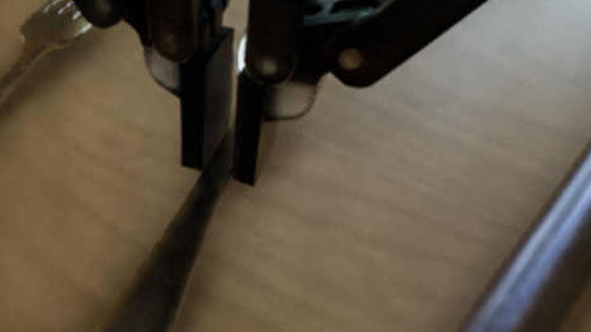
**At what distance from the camera does pixel 193,102 appear?**
0.145 m

**Determine whether pixel 233,307 is positioned farther from the camera than pixel 413,241.**
Nope

**Quick one: how much further out is pixel 510,209 than pixel 112,292?**
0.044 m

**Compute the depth difference, pixel 462,49 minus pixel 93,167.**
0.075 m

